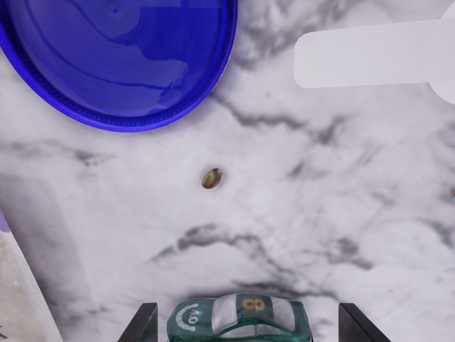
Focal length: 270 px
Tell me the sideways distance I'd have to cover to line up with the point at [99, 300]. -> 8.2cm left
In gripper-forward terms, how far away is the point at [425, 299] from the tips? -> 0.8cm
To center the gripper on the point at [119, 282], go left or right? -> left
